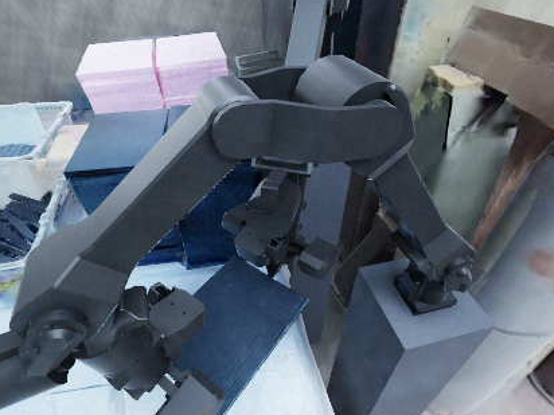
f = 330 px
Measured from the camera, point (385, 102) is 8.0 inches away.
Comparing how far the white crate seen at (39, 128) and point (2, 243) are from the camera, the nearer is point (2, 243).
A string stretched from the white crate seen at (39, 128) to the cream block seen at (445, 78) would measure 48.8 inches.
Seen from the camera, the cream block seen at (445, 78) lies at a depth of 29.5 inches.
